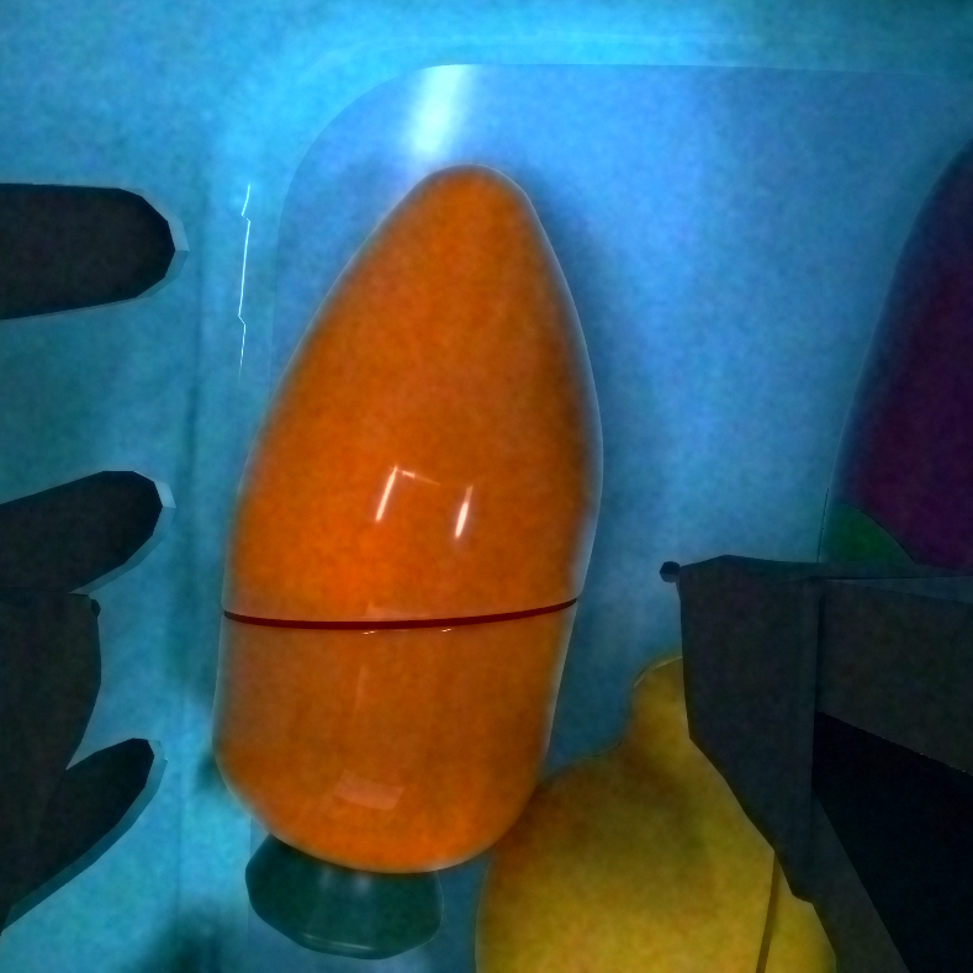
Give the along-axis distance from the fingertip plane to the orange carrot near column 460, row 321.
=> 0.4 inches
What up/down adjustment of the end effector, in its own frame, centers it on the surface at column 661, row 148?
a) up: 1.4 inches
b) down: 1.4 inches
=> a
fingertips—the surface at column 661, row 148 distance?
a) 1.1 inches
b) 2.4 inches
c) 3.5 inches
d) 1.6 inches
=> b
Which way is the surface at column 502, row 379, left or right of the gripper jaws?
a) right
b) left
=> a
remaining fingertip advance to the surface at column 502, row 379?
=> 0.3 inches
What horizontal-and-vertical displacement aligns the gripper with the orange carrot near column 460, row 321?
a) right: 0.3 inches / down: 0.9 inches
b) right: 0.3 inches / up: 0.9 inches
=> b
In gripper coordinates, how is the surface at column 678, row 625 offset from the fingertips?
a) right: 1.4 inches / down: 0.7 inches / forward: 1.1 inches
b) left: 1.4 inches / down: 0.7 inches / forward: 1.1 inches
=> a
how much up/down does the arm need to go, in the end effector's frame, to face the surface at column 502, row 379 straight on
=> up: 0.7 inches
